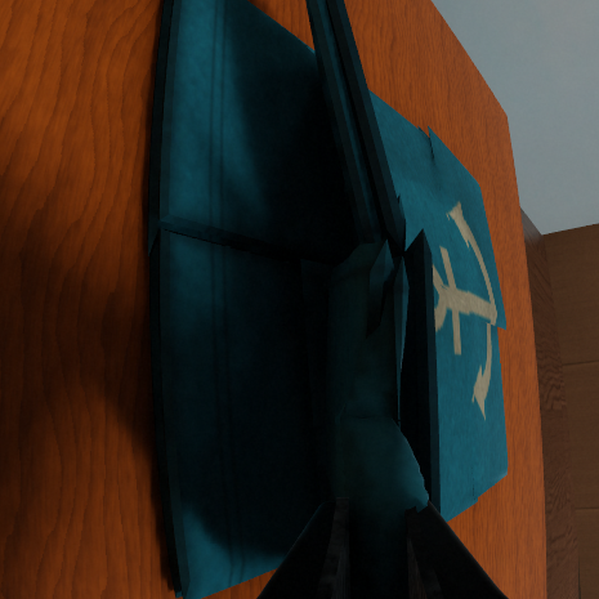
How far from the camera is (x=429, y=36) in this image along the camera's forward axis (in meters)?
0.34

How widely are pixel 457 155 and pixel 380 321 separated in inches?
10.30

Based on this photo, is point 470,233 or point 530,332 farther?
point 530,332

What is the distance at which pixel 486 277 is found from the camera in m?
0.27

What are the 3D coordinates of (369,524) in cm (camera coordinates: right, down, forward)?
(1.0, 3.4, 7.9)

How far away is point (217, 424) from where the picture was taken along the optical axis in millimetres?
128

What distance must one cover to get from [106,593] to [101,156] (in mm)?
96

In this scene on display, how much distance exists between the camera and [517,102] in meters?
0.60

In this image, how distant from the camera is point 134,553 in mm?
111

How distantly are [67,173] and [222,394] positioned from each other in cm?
6.2

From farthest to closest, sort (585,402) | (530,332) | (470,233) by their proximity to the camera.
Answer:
(585,402) → (530,332) → (470,233)

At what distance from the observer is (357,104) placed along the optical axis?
124 mm

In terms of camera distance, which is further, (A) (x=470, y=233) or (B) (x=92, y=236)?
(A) (x=470, y=233)

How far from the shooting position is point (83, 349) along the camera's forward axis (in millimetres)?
113

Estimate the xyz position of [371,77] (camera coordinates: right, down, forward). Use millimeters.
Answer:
(32, -105, 250)

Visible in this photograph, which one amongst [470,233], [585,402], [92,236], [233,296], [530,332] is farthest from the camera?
[585,402]

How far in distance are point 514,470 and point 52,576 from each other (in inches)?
12.37

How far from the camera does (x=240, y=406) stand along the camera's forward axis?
0.444ft

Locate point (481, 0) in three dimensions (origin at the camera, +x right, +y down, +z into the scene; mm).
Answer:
(156, -277, 443)

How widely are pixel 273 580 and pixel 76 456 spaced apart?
0.06m

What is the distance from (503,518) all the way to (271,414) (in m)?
0.23

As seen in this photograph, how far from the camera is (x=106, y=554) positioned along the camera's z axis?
106mm
